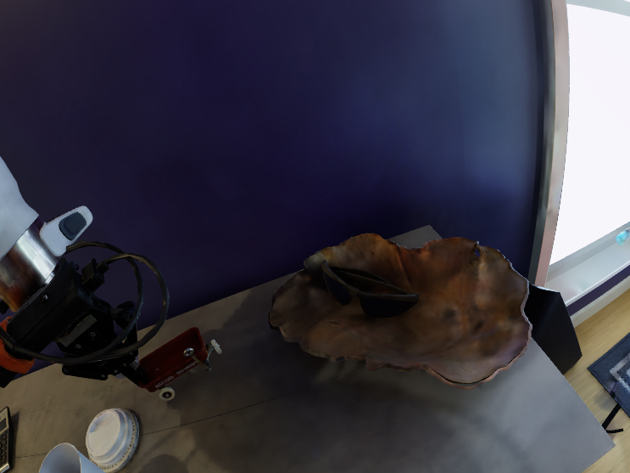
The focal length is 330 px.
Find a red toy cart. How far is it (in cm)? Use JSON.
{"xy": [167, 368], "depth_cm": 35.9}
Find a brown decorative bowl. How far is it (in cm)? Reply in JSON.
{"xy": [486, 336], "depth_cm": 34.9}
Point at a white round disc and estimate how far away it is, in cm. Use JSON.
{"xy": [112, 470], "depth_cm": 29.3}
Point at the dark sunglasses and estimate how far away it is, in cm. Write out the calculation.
Location: (375, 301)
Edges: (324, 275), (408, 309)
Size in pixels = sqrt((408 - 324)^2 + (309 - 275)^2) = 91 px
Real size ≈ 11.5 cm
Depth = focal length * real size / size in pixels = 330 * 11.5 / 91 = 41.7 cm
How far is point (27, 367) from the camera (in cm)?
16.7
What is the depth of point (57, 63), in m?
0.255
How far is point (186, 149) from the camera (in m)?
0.406
